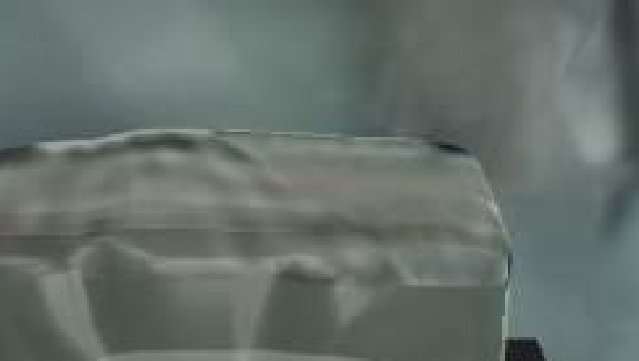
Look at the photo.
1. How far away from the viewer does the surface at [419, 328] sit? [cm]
14.2 cm
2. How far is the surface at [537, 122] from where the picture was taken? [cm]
18.6 cm
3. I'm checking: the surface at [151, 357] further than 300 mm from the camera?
no
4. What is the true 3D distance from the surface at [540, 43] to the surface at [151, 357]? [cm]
6.7 cm
